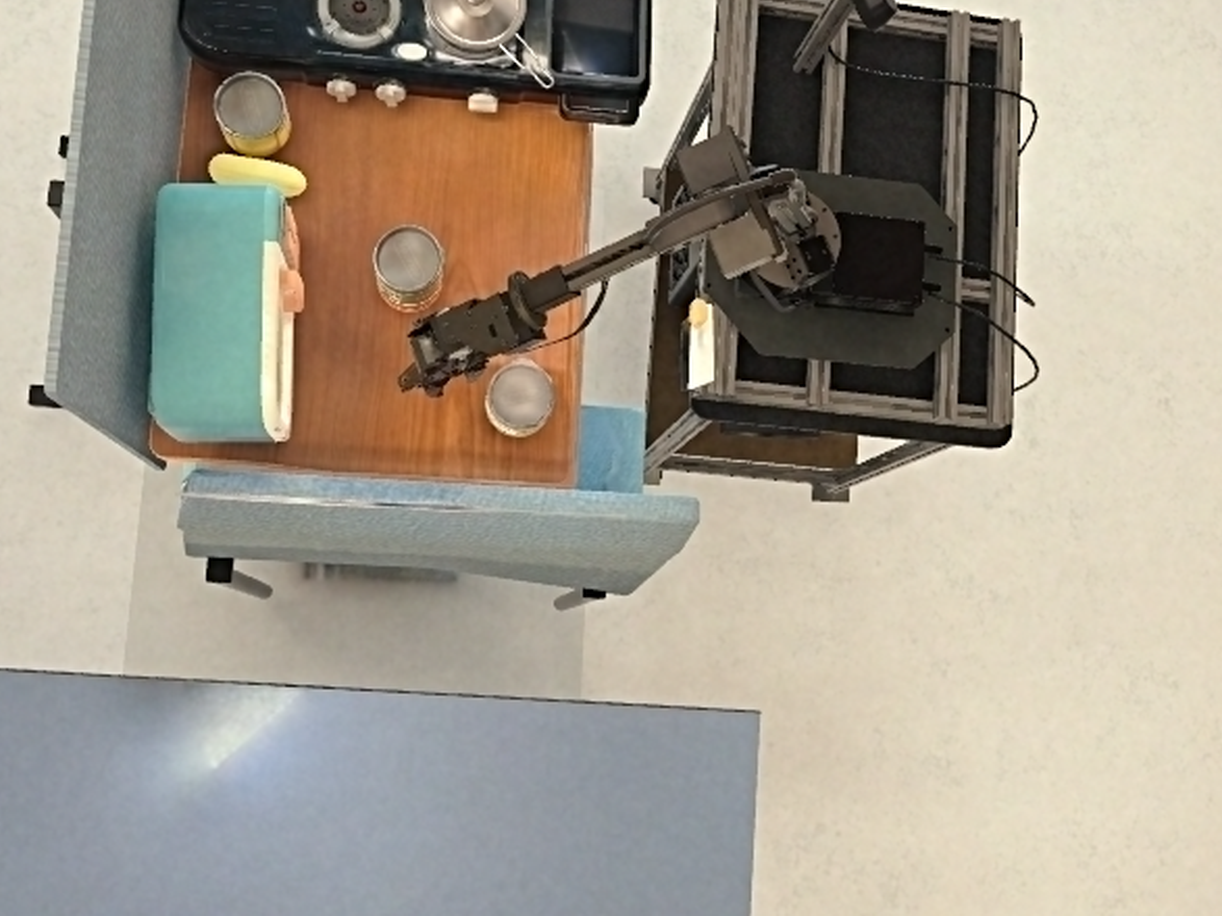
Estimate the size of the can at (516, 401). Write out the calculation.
Real size ≈ 7.4 cm
Endpoints: (493, 425), (546, 372)
Size in pixels = sqrt((546 - 493)^2 + (425 - 372)^2) = 75 px
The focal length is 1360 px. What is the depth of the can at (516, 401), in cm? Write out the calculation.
Distance = focal length * real size / size in pixels = 1360 * 7.4 / 75 = 134.2 cm
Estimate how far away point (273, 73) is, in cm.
135.5
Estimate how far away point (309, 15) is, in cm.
134.8
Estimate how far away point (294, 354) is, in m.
1.331
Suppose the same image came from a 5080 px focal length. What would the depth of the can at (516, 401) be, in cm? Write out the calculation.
Distance = focal length * real size / size in pixels = 5080 * 7.4 / 75 = 501.2 cm
